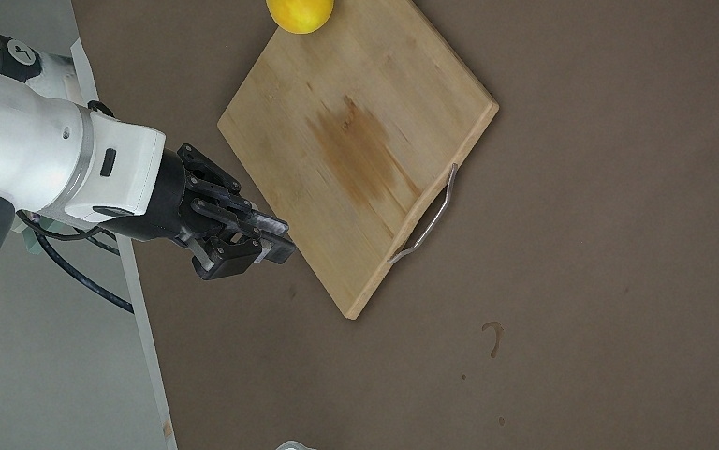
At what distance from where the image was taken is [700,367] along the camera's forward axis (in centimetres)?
189.4

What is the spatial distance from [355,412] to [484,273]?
18.6 centimetres

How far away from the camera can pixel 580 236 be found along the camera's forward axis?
6.680 ft

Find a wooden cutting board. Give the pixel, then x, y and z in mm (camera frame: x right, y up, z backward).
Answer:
[391,118], at (29, 96, -2248)

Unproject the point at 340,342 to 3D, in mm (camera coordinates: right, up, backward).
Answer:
(-17, -106, -2240)

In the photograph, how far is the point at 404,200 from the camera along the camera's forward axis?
220.2 cm

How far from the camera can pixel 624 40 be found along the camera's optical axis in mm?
2059

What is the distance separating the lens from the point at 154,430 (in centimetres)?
336.3

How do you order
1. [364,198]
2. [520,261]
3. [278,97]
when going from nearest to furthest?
[520,261] → [364,198] → [278,97]

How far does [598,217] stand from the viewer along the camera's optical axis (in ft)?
6.647

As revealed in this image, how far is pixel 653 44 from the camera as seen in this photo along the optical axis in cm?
203.1

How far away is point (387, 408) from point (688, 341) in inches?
13.77

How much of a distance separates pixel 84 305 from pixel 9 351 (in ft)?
0.629

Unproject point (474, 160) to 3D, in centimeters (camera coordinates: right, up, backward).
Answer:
(10.0, 5.6, -216.6)

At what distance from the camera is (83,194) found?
6.005 feet

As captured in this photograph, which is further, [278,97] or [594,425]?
[278,97]

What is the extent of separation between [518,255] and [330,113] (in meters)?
0.312

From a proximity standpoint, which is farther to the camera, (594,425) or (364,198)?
(364,198)
